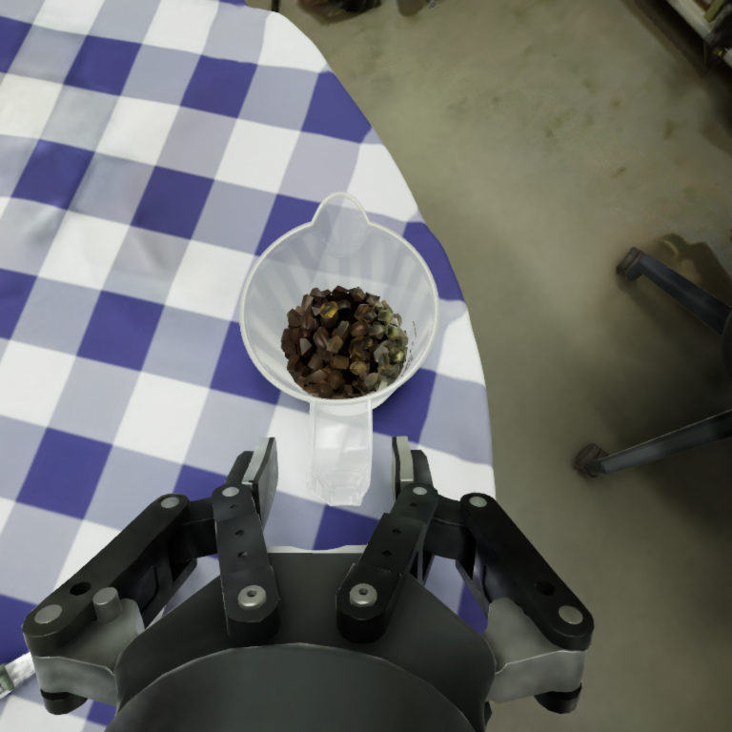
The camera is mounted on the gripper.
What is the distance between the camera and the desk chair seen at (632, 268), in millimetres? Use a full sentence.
The distance between the lens and the desk chair seen at (632, 268) is 1001 mm.
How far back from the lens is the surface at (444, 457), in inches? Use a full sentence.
The camera is separated from the surface at (444, 457) by 11.3 in.
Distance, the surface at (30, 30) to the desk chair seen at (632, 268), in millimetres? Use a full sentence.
The estimated distance from the desk chair seen at (632, 268) to the surface at (30, 30) is 984 mm.
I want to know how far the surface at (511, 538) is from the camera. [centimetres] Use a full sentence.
From where the picture was taken, the surface at (511, 538) is about 15.0 cm away.
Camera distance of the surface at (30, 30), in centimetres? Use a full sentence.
The surface at (30, 30) sits 36.2 cm from the camera.
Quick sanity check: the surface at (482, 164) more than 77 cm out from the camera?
yep
